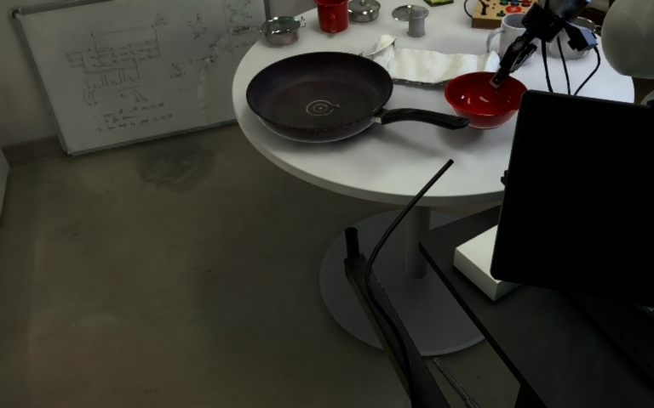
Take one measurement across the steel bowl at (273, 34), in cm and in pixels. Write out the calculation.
Real span ≈ 10.8 cm
Edge pixels: (258, 31), (299, 31)
Span in the image = 299 - 258 = 41 px
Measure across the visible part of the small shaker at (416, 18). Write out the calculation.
Real span ≈ 7.6 cm
Edge pixels: (416, 6), (416, 37)
Span in the image = 37 - 6 = 31 px
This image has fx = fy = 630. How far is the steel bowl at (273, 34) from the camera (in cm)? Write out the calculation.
Distance = focal length · real span / span in the image = 630 · 10.8 / 41 = 166.0 cm
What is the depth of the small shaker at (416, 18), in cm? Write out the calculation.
Distance = focal length · real span / span in the image = 630 · 7.6 / 31 = 154.5 cm
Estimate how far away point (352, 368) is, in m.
1.739
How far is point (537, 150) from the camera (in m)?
0.312
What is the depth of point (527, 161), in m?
0.314
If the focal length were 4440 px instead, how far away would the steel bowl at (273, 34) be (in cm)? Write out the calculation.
Distance = focal length · real span / span in the image = 4440 · 10.8 / 41 = 1169.6 cm
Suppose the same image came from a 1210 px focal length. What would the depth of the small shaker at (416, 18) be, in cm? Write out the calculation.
Distance = focal length · real span / span in the image = 1210 · 7.6 / 31 = 296.6 cm
